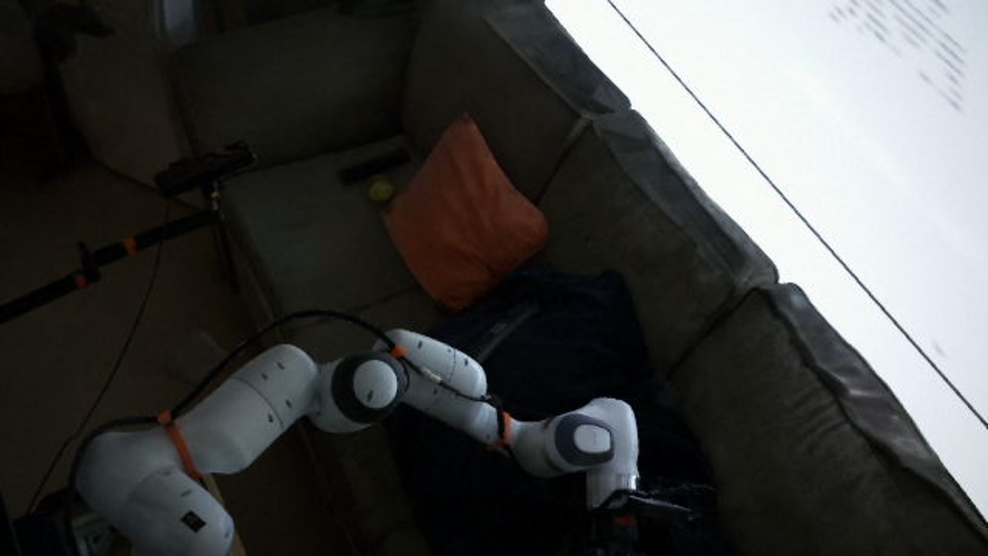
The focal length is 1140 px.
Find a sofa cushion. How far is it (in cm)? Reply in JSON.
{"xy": [592, 203], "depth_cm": 236.7}
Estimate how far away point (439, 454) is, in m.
2.185
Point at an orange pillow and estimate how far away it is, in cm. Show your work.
Location: (457, 213)
Edge pixels: (402, 257), (507, 178)
Size in the image = √((507 − 402)² + (257 − 178)²) = 131 px
Real size ≈ 29.4 cm
Distance from the camera = focal length × real size ÷ size in the image = 1140 × 29.4 ÷ 131 = 255.8 cm
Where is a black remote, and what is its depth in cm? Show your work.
Location: (392, 159)
Edge pixels: (339, 178), (408, 153)
Size in the image = √((408 − 339)² + (178 − 153)²) = 73 px
Real size ≈ 18.7 cm
Distance from the camera = focal length × real size ÷ size in the image = 1140 × 18.7 ÷ 73 = 292.0 cm
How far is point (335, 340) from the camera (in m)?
2.533
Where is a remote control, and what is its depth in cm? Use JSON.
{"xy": [485, 349], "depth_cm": 219.9}
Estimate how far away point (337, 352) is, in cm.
251.5
